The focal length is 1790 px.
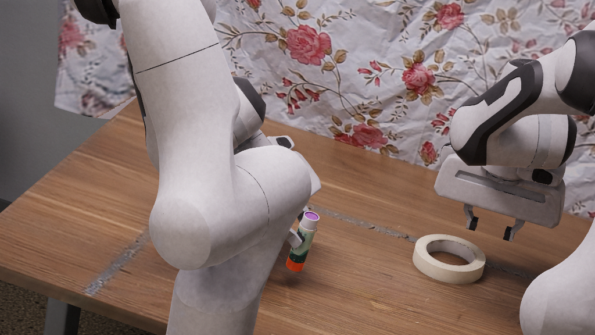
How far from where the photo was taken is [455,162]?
276.2cm

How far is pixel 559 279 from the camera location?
2.09m

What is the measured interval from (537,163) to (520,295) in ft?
0.97

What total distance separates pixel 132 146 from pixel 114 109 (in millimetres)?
244

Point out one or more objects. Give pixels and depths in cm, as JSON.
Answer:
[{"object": "tape roll", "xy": [422, 246], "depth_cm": 285.8}, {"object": "glue stick", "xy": [298, 254], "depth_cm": 269.3}]

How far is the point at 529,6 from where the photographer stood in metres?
2.98

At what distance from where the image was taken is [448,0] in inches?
118.36

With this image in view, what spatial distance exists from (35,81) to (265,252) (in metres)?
2.06

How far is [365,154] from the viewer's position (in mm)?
3169

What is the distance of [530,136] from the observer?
258.7 cm

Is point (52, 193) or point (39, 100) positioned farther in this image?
point (39, 100)

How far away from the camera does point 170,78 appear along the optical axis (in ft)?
7.04

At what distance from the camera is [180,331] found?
225.6 centimetres

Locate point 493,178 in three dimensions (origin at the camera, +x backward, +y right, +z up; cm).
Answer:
(-274.3, 29.9, -1.7)

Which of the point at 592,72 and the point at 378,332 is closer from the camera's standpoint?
the point at 592,72

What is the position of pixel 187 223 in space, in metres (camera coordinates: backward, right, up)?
(-2.105, -0.128, -0.066)

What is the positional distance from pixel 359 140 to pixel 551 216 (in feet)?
1.75

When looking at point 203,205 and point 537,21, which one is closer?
point 203,205
